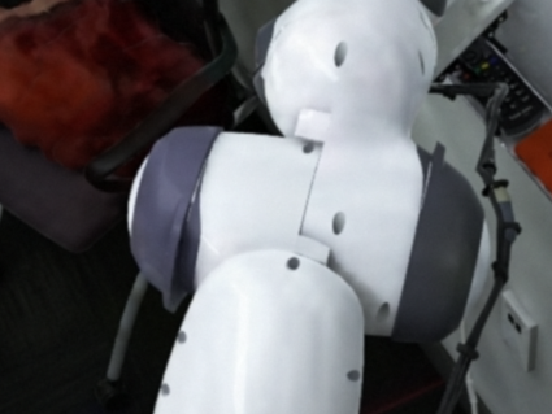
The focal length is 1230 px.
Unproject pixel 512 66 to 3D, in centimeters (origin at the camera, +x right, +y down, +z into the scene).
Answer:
(25.5, -15.2, 135.7)

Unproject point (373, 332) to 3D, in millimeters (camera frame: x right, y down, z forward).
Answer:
(58, 75, 738)

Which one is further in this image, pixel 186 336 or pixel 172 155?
pixel 172 155

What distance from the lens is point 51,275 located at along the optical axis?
2.492 meters

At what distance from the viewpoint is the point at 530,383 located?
182.1 cm

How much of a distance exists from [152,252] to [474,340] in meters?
0.196

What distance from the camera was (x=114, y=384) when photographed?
2.226 metres

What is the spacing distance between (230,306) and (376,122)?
0.172 m

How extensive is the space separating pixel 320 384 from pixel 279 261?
69 mm

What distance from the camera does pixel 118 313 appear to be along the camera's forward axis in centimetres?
241.0

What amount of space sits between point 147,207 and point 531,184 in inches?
34.96

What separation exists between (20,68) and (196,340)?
1.554m

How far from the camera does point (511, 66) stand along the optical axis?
1.358 m

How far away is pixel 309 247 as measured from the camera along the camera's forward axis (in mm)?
694

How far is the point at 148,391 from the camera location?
2287 millimetres

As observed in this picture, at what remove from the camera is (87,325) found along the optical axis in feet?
7.878

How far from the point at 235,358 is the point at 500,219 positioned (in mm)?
213

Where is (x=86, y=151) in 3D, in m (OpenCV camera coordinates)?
(-0.307, -0.091, 1.982)

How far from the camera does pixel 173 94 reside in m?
1.880
